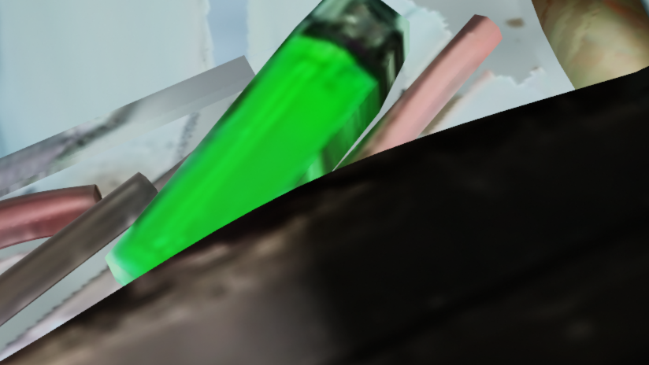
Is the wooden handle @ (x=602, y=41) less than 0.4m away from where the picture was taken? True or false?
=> True.
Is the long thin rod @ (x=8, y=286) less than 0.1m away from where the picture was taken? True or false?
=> False.
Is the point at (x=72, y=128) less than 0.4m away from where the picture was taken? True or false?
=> True.
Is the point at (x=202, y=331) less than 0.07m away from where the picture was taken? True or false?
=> False.
